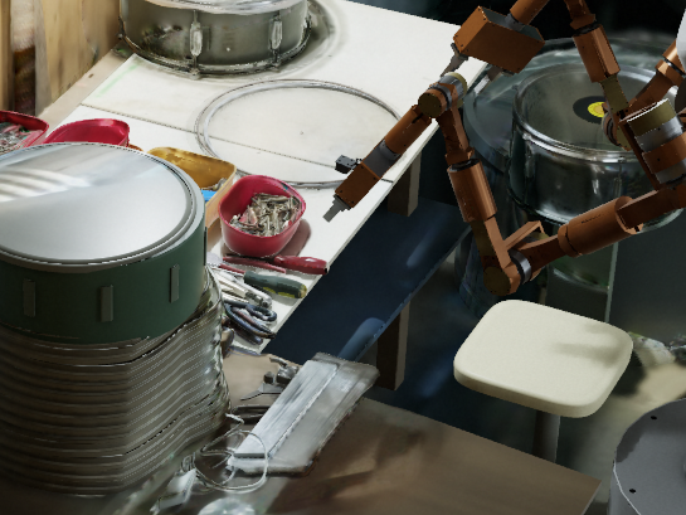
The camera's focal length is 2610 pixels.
what depth is the green yellow screwdriver @ 287,290 at
Answer in meters. Format: JSON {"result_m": 4.52}
Depth estimate for the green drum @ 30,228, please. Answer in meters. Format: JSON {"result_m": 3.94}
Estimate the true distance between the green yellow screwdriver @ 287,290 and the cream stool @ 545,343. Answer in meters. Format: JSON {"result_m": 0.77}
